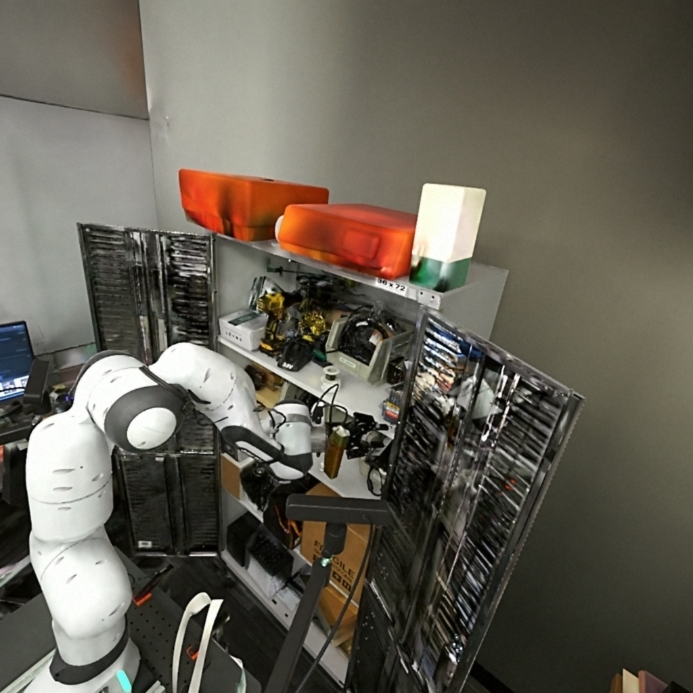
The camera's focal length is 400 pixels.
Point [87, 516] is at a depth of 61.4 cm.
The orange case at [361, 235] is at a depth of 91.5 cm.
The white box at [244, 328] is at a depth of 144.4 cm.
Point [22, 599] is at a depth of 176.9 cm.
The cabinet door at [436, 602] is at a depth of 95.0 cm.
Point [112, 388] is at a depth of 58.7 cm.
